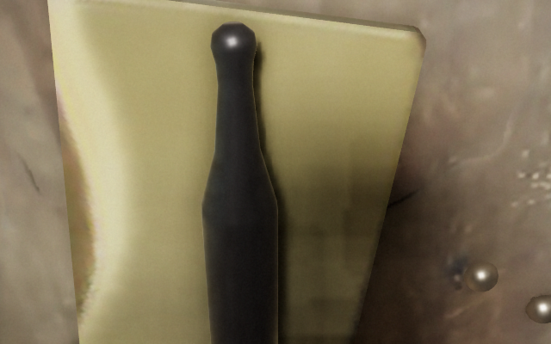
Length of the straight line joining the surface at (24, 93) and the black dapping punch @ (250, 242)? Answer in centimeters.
Close to 4.5 cm.

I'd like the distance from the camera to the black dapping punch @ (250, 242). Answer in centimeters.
Close to 10.3 cm.

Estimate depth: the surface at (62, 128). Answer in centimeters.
Its depth is about 10.5 cm.

